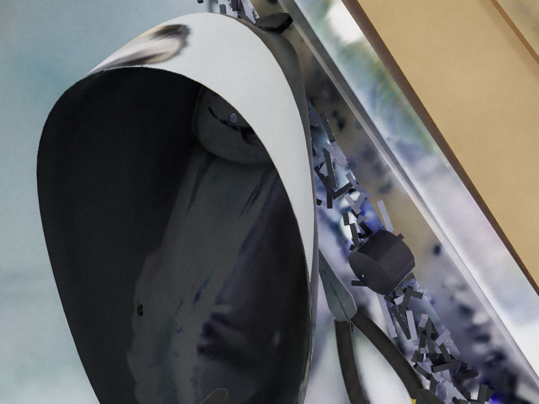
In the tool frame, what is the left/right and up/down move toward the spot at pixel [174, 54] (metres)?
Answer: Left 0.049 metres, up 0.083 metres.
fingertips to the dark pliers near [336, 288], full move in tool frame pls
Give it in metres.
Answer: Right 0.010 metres, down 0.036 metres, forward 0.122 metres.
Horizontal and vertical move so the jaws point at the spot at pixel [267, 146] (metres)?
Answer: Left 0.018 metres, up 0.055 metres.
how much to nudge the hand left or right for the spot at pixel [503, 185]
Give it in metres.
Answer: Right 0.093 metres.
